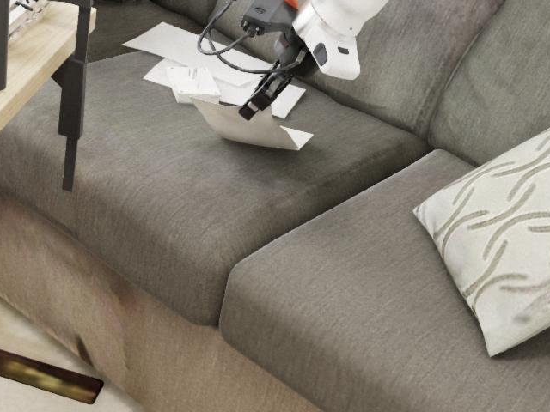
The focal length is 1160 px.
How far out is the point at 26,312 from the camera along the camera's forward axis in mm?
2154

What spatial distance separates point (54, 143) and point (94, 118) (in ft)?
0.289

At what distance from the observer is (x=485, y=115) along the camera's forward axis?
206.1 cm

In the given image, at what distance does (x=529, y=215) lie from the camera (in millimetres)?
1701

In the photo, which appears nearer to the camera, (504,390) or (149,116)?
(504,390)

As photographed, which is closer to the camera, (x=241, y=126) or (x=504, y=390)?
(x=504, y=390)

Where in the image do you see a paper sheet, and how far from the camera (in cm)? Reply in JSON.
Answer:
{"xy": [220, 115], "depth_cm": 187.7}

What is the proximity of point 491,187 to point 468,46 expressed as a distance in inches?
16.64

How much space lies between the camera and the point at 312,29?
5.407ft

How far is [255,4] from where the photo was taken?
165.8 cm

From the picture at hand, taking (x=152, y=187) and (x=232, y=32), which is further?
(x=232, y=32)

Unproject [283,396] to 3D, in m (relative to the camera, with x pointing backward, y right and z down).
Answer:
(-1.792, 0.013, 0.295)

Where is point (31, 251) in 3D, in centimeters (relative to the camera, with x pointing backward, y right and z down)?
(-207.2, -43.6, 8.1)

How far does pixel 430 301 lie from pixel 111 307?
57.6 cm

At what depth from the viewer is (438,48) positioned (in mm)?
2116

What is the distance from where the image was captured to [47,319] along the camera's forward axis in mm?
2117

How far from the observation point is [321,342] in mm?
1657

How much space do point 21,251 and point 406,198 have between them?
2.297 ft
